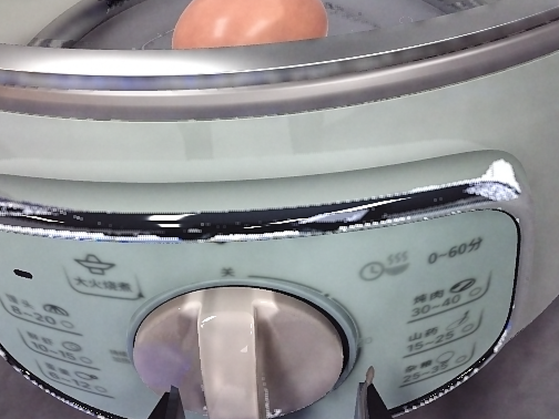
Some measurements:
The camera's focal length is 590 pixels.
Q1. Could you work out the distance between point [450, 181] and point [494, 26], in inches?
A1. About 0.9 in.

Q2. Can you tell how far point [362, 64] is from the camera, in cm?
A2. About 8.3 cm.

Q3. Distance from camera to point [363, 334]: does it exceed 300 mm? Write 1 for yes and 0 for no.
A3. 0

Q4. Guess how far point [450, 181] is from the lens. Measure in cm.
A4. About 9.4 cm.

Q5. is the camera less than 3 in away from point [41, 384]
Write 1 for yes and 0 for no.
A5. 0

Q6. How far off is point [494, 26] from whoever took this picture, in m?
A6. About 0.085 m.

